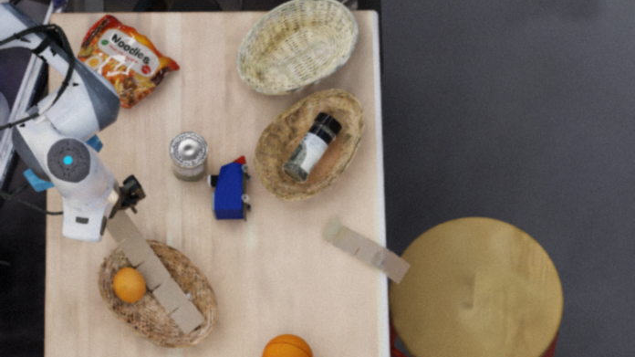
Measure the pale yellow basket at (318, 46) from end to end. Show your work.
Real span ≈ 23.6 cm
Opposite edges: (239, 74), (354, 16)
Span in the image = √((354 - 239)² + (74 - 16)²) = 129 px
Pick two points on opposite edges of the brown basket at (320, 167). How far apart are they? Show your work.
Real span ≈ 23.4 cm
Opposite edges: (266, 188), (356, 97)
Span in the image = √((356 - 266)² + (188 - 97)²) = 128 px
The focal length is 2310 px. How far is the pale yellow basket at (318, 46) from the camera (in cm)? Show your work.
Distance = focal length × real span / span in the image = 2310 × 23.6 / 129 = 422.6 cm
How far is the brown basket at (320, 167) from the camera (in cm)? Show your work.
Distance = focal length × real span / span in the image = 2310 × 23.4 / 128 = 422.3 cm
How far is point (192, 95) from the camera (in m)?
4.167
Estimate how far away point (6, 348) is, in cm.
503.3
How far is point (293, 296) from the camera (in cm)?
405.6
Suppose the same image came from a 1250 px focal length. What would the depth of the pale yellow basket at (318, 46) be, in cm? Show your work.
Distance = focal length × real span / span in the image = 1250 × 23.6 / 129 = 228.7 cm
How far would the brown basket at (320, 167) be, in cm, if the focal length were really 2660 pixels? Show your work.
Distance = focal length × real span / span in the image = 2660 × 23.4 / 128 = 486.3 cm
